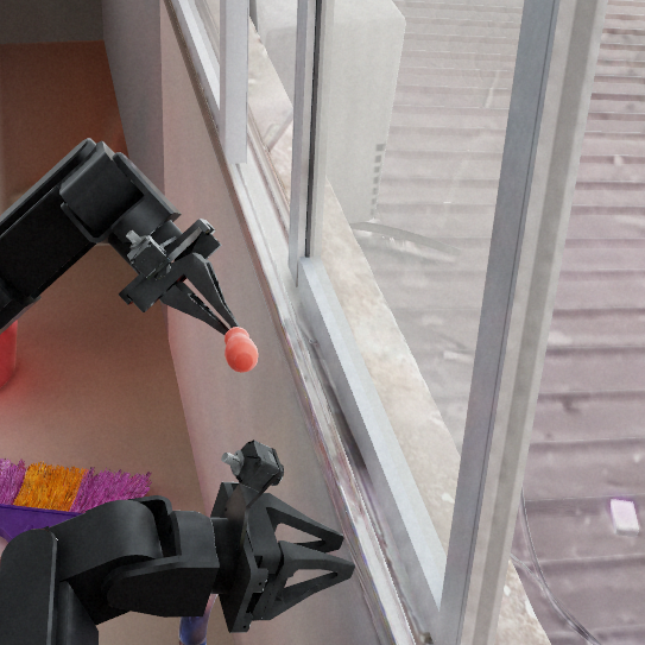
The distance between the lens and the grey framed window sash at pixel 474,51 is 87 cm.
From the viewpoint of this photo, pixel 130,212 is 115 cm away.
The purple brush at pixel 5,513 lies at roughly 228 cm from the camera.
Pixel 293,301 lies at roughly 150 cm from the camera.
The estimated depth of pixel 288,87 from the camera is 292 cm.
The distance from pixel 293,301 to the purple brush at pixel 5,513 is 102 cm.
From the camera's viewpoint, the closer of pixel 280,282 and pixel 599,570 is pixel 280,282.
The camera sees pixel 169,175 at a depth of 246 cm.
